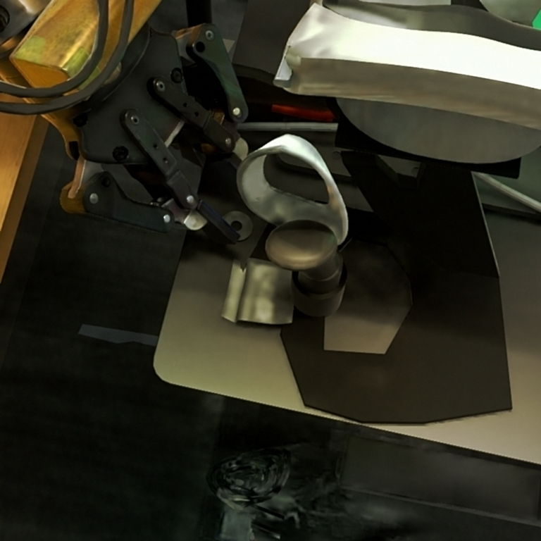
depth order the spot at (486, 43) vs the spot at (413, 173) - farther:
the spot at (413, 173)
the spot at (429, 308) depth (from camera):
23.4 inches
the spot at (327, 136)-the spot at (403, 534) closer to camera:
the spot at (327, 136)
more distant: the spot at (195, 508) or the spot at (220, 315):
the spot at (195, 508)
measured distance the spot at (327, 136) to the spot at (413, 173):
2.3 inches
